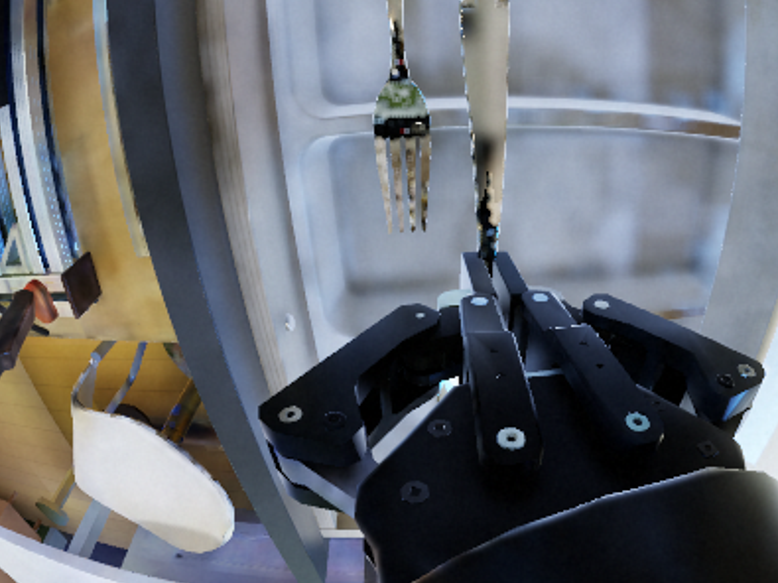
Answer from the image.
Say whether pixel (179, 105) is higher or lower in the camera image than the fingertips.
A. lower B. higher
B
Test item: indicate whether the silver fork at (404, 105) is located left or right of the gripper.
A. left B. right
A
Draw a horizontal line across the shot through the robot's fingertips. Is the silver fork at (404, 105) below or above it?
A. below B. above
B
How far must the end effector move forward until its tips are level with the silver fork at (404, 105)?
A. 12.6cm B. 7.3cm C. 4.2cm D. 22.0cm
C
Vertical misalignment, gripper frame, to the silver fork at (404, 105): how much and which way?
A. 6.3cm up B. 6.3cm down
A
